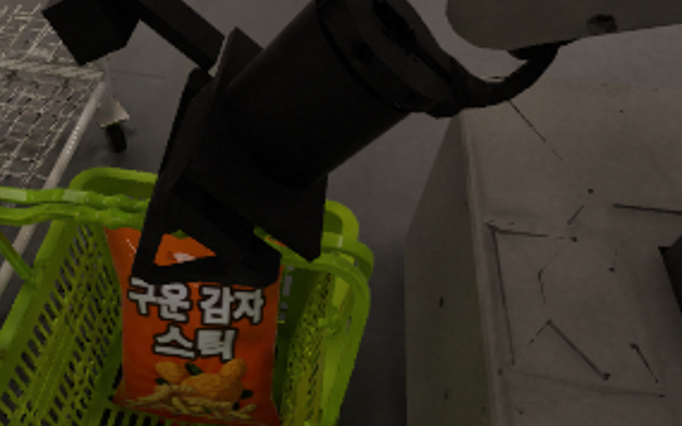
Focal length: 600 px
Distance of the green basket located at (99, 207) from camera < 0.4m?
yes
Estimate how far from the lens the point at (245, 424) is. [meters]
0.558
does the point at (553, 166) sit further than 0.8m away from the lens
no
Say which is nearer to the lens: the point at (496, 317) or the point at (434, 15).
point at (496, 317)
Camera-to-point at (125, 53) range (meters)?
0.964
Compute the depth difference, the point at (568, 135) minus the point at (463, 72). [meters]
0.303
